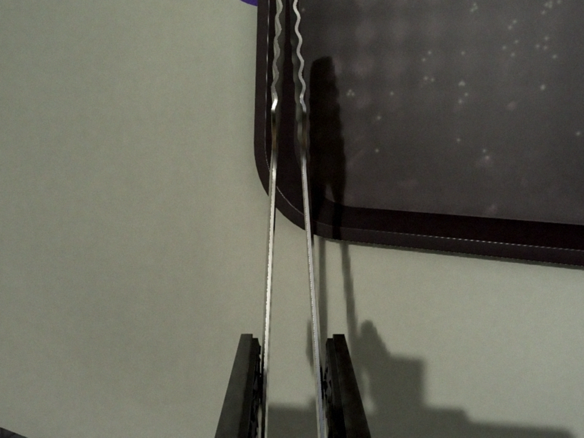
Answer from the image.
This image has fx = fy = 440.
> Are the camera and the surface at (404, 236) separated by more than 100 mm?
Yep
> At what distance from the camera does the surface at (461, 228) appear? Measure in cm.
21.2
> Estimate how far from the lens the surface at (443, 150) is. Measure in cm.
22.0
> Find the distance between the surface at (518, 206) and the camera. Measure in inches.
8.3
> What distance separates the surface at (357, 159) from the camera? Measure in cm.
23.6
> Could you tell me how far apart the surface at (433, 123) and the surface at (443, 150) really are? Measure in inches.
0.6
